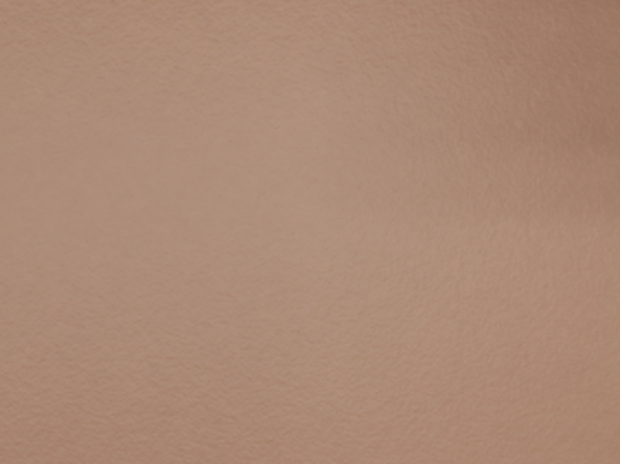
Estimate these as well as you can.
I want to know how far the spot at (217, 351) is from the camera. The distance between the camera and the spot at (217, 351) comes out to 21.0 in.
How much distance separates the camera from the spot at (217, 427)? The spot at (217, 427) appears at a camera distance of 21.3 in.
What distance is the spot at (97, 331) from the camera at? The spot at (97, 331) appears at a camera distance of 21.0 in.
